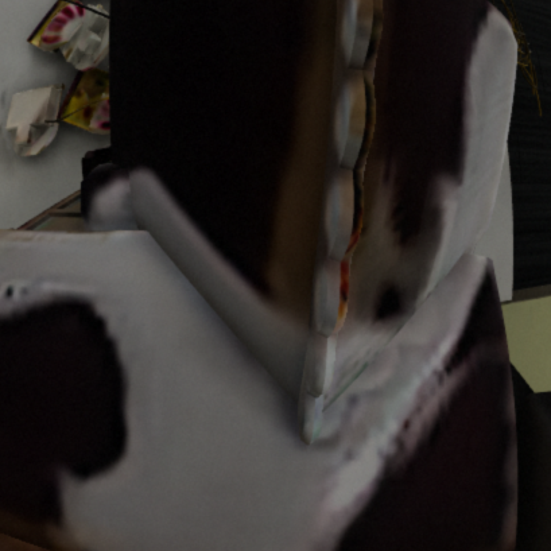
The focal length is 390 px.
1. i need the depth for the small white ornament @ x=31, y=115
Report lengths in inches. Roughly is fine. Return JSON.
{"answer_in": 7}
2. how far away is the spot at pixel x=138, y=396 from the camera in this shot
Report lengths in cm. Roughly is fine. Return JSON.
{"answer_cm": 3}
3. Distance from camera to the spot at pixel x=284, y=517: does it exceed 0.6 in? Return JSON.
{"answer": true}
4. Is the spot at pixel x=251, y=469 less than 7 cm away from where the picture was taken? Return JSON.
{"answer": true}
